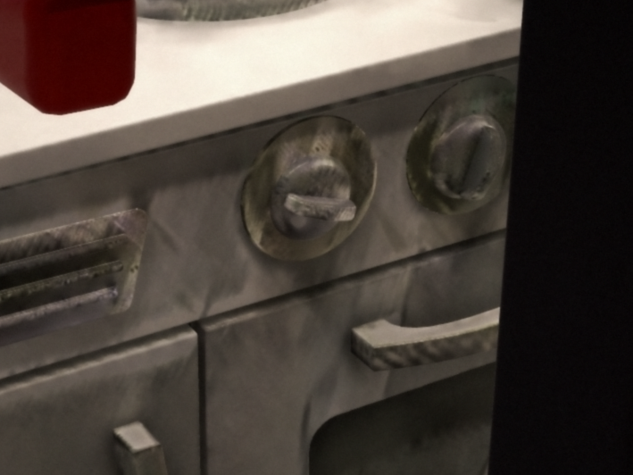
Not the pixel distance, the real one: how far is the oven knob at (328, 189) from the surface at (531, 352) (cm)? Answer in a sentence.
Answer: The distance of the oven knob at (328, 189) from the surface at (531, 352) is about 26.6 centimetres.
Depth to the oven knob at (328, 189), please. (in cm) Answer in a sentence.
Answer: The range from the camera to the oven knob at (328, 189) is 65.8 centimetres.
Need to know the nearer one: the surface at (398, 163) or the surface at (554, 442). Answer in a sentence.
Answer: Of the surface at (398, 163) and the surface at (554, 442), the camera is closer to the surface at (554, 442).
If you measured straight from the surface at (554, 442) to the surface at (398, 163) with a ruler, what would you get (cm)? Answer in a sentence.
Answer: Measured in 3D, the distance from the surface at (554, 442) to the surface at (398, 163) is 29.3 centimetres.
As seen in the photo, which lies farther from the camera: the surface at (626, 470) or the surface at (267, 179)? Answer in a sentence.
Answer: From the camera's viewpoint, the farther of the surface at (626, 470) and the surface at (267, 179) is the surface at (267, 179).
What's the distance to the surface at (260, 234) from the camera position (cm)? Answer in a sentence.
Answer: From where the picture was taken, the surface at (260, 234) is about 65.8 centimetres away.
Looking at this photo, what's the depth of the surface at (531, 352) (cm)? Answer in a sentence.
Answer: The range from the camera to the surface at (531, 352) is 40.0 centimetres.
